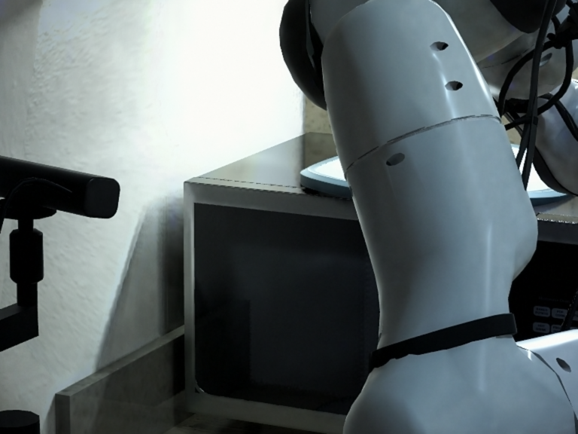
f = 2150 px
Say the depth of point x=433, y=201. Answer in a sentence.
The camera's distance to point x=433, y=201 comes out to 1.36 metres.
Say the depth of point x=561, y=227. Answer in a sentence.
The camera's distance to point x=561, y=227 comes out to 2.11 metres.
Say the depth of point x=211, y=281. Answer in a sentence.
The camera's distance to point x=211, y=281 comes out to 2.28 metres.
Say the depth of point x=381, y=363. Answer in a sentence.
The camera's distance to point x=381, y=363 comes out to 1.34 metres.
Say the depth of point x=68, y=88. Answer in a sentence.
The camera's distance to point x=68, y=88 comes out to 2.11 metres.
